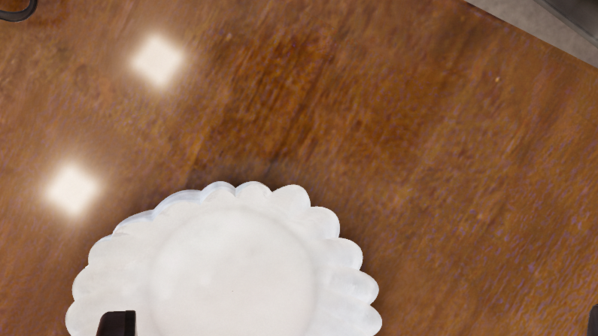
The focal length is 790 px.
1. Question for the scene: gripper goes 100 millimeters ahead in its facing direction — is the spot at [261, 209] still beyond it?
yes
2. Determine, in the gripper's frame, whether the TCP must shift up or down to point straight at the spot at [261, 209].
down
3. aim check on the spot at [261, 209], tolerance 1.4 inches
no
